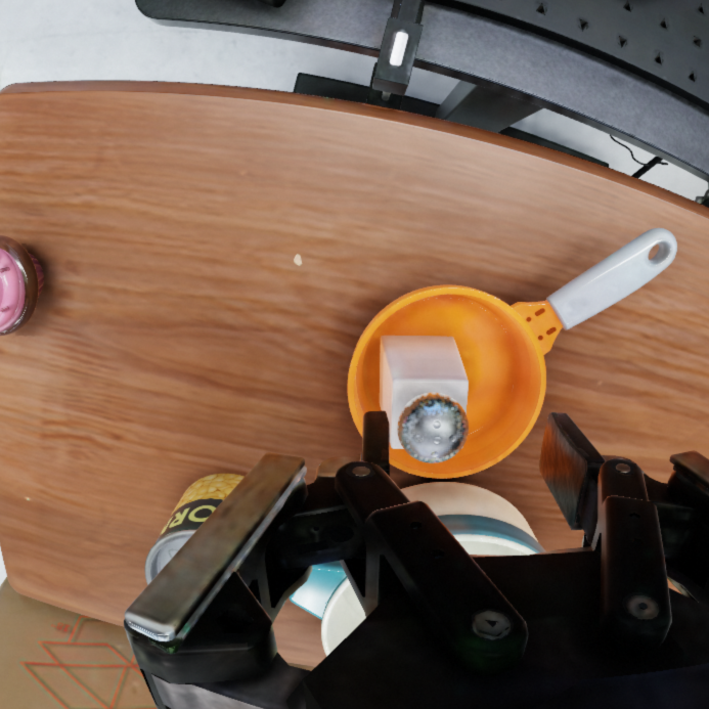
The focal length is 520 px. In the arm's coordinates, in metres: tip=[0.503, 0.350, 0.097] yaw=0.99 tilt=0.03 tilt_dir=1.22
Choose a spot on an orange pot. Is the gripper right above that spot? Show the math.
Orange pot: pixel (500, 341)
Spot straight below the gripper: (460, 425)
Gap right in the picture ~ 0.033 m
Gap up in the picture ~ 0.010 m
Picture right, in the arm's axes = (cos(yaw), sin(yaw)) = (cos(0.99), sin(0.99)) = (0.549, 0.836)
Picture up, in the arm's axes = (-sin(yaw), cos(yaw)) = (-0.836, 0.549)
Move = gap right * picture right + gap up * picture up = 0.033 * (0.549, 0.836) + 0.010 * (-0.836, 0.549) = (0.010, 0.033) m
Goal = tip + move = (0.503, 0.350) + (0.010, 0.033) = (0.513, 0.383) m
Length of the move = sqrt(0.010**2 + 0.033**2) = 0.034 m
Lined up (within 0.02 m)? 0.034 >= 0.02, so no
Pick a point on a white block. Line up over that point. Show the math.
White block: pixel (428, 433)
Spot straight below the gripper: (460, 425)
Gap right in the picture ~ -0.012 m
Gap up in the picture ~ -0.002 m
Picture right, in the arm's axes = (cos(yaw), sin(yaw)) = (cos(0.99), sin(0.99)) = (0.549, 0.836)
Picture up, in the arm's axes = (-sin(yaw), cos(yaw)) = (-0.836, 0.549)
Move = gap right * picture right + gap up * picture up = -0.012 * (0.549, 0.836) + (-0.002) * (-0.836, 0.549) = (-0.005, -0.011) m
Goal = tip + move = (0.503, 0.350) + (-0.005, -0.011) = (0.498, 0.339) m
Length of the move = sqrt((-0.005)**2 + (-0.011)**2) = 0.012 m
Lined up before moving (within 0.02 m)? 0.012 < 0.02, so yes
